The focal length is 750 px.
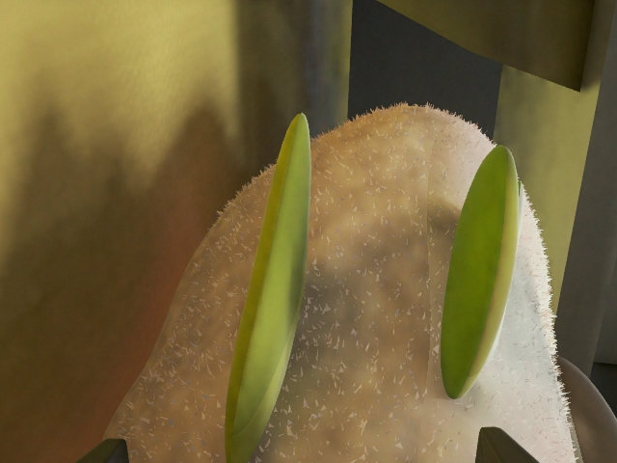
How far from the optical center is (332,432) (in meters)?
0.118

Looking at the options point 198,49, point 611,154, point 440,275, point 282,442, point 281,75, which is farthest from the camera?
point 281,75

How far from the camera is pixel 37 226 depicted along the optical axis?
12.9 cm

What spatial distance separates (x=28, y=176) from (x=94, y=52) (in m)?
0.033

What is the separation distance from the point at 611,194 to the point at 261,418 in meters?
0.164

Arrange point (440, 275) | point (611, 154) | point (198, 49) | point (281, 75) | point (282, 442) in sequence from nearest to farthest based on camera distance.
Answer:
1. point (282, 442)
2. point (440, 275)
3. point (198, 49)
4. point (611, 154)
5. point (281, 75)

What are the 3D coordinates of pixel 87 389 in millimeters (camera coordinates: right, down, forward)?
(-45, 32, 155)

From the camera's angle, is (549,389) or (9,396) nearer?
(9,396)

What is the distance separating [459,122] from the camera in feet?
0.650

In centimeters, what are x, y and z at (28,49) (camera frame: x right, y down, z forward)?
(-4.5, -2.9, 12.1)

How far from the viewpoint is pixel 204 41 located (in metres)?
0.214

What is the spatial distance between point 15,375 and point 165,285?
7.4 cm

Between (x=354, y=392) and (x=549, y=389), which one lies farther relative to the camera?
(x=549, y=389)

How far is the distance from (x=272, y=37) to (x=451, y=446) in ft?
0.723

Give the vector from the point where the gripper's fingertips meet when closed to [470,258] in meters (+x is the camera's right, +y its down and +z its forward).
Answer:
(0.027, -0.031, 0.006)

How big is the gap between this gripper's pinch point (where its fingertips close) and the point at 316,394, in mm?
16

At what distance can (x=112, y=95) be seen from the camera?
0.507ft

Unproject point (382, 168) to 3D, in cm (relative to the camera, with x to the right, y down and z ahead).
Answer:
(1.7, -1.5, 17.5)

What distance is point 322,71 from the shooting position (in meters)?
0.459

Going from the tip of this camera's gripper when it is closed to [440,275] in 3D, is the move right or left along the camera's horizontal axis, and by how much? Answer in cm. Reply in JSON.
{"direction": "right", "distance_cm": 2.8}

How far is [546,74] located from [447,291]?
143mm

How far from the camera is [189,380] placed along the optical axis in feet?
0.465

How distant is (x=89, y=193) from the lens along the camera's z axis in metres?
0.148

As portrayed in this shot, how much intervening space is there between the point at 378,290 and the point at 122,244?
0.193ft

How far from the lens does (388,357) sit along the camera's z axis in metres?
0.135

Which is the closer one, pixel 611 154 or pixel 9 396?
pixel 9 396
